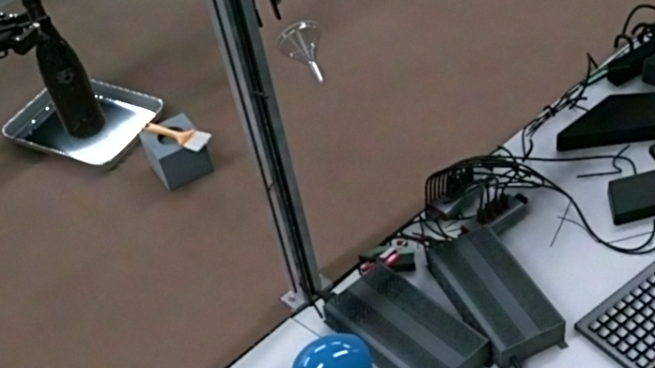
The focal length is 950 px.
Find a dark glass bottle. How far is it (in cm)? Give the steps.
Location: (76, 108)
Edges: (43, 30), (92, 136)
Apparent size = sqrt((92 - 43)^2 + (136 - 30)^2) = 117 px
Real size ≈ 22.4 cm
Distance from the camera = focal length * real size / apparent size = 950 * 22.4 / 117 = 181.9 cm
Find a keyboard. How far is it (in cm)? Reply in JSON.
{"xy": [648, 340], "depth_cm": 142.2}
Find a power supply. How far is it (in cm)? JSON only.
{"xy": [395, 310], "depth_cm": 145.9}
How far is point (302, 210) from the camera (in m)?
1.412
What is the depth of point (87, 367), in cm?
149.6
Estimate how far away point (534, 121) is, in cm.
178.1
